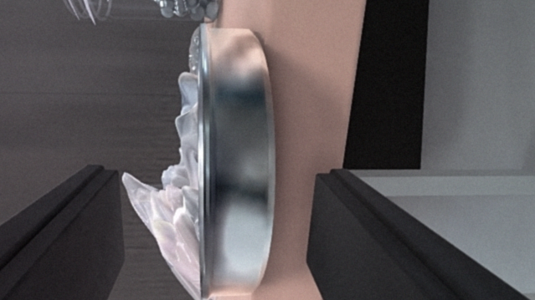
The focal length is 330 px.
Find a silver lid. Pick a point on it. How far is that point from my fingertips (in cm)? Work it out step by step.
Where the fingertips would meet: pixel (217, 217), depth ≈ 7.4 cm
Silver lid: pixel (247, 100), depth ≈ 7.0 cm
Ahead = object depth - fingertip depth = 7.0 - 7.4 = -0.4 cm
Right of the fingertips ≈ 0.7 cm
Down from the fingertips ≈ -2.5 cm
Total distance = √(ahead² + right² + down²) = √((-0.4)² + 0.7² + (-2.5)²) = 2.6 cm
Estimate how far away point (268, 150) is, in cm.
6.9
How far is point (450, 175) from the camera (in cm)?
71.7
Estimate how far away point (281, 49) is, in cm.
8.3
